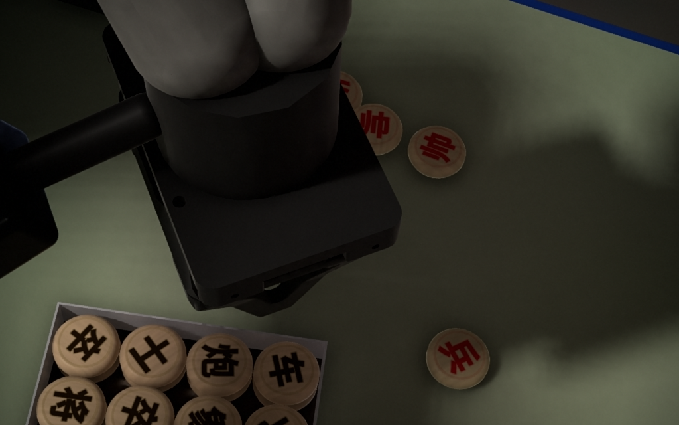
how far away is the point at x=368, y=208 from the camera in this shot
36.4 centimetres
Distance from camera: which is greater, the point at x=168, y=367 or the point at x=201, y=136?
the point at x=168, y=367
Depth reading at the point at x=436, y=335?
51.7 centimetres
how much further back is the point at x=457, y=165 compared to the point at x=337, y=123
18.8 centimetres
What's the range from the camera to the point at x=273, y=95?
32.9 centimetres
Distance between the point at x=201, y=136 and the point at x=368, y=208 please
5.8 centimetres
